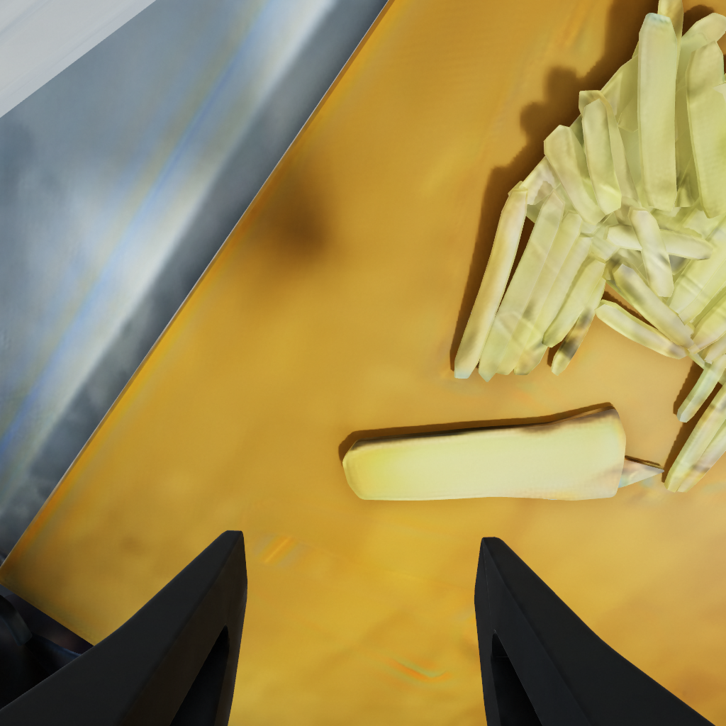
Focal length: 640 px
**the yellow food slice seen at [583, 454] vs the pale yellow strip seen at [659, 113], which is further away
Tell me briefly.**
Looks like the yellow food slice.

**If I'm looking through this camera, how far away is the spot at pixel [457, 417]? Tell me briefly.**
Maybe 18.2cm.

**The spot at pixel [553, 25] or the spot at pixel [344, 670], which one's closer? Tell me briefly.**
That's the spot at pixel [553, 25].

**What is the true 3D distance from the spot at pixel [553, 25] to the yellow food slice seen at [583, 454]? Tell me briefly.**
I'd say 10.7cm.

